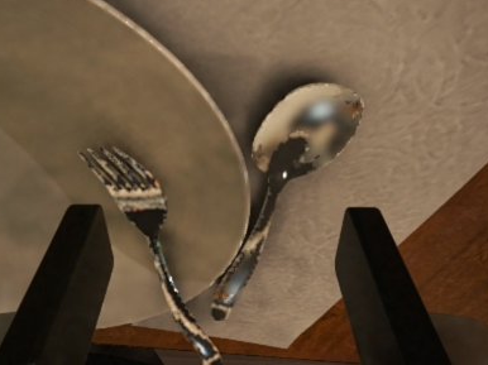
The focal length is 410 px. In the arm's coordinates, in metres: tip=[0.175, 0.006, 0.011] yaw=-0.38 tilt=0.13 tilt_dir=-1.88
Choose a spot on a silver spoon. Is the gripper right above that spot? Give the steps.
Silver spoon: at (307, 135)
Spot straight below the gripper: (224, 65)
Error right in the image: about 0.037 m
Error up in the image: about -0.033 m
Image right, in the arm's axes = (cos(yaw), sin(yaw)) = (cos(-0.38), sin(-0.38)) = (0.929, -0.371)
Image up, in the arm's axes = (-sin(yaw), cos(yaw)) = (0.371, 0.929)
Move = error right * image right + error up * image up = 0.037 * (0.929, -0.371) + (-0.033) * (0.371, 0.929) = (0.022, -0.044) m
Goal = tip + move = (0.175, 0.006) + (0.022, -0.044) = (0.197, -0.038) m
Length of the move = sqrt(0.022^2 + (-0.044)^2) = 0.049 m
Lined up (within 0.02 m)? 0.049 >= 0.02, so no
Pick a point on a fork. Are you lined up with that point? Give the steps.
Fork: at (139, 200)
Spot straight below the gripper: (224, 65)
Error right in the image: about -0.041 m
Error up in the image: about -0.065 m
Image right, in the arm's axes = (cos(yaw), sin(yaw)) = (cos(-0.38), sin(-0.38)) = (0.929, -0.371)
Image up, in the arm's axes = (-sin(yaw), cos(yaw)) = (0.371, 0.929)
Move = error right * image right + error up * image up = -0.041 * (0.929, -0.371) + (-0.065) * (0.371, 0.929) = (-0.062, -0.045) m
Goal = tip + move = (0.175, 0.006) + (-0.062, -0.045) = (0.113, -0.039) m
Length of the move = sqrt((-0.062)^2 + (-0.045)^2) = 0.077 m
Lined up (within 0.02 m)? 0.077 >= 0.02, so no
